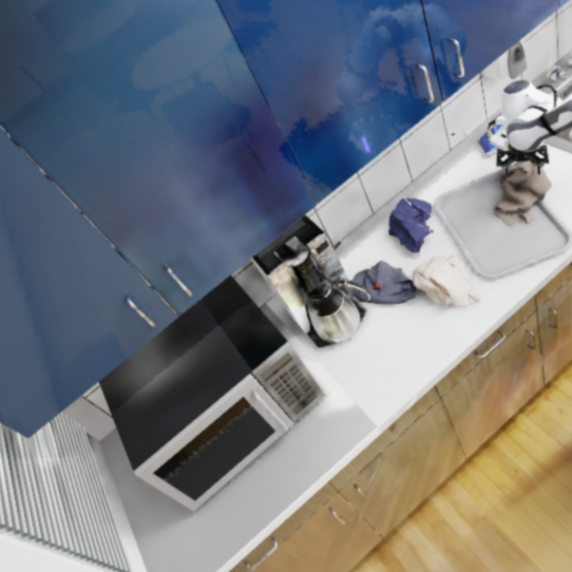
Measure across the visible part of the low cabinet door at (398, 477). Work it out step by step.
Physical span ~ 42.5 cm
Edges: (360, 514), (452, 427)
Apparent span = sqrt((452 - 360)**2 + (514 - 427)**2) = 127 px
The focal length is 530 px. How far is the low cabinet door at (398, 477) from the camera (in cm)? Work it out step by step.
Distance = focal length * physical span / apparent span = 530 * 42.5 / 127 = 177.4 cm
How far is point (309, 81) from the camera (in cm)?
114.4
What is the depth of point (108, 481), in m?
1.67
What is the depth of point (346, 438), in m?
1.49
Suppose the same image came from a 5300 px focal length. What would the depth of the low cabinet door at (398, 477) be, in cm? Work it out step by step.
Distance = focal length * physical span / apparent span = 5300 * 42.5 / 127 = 1773.6 cm
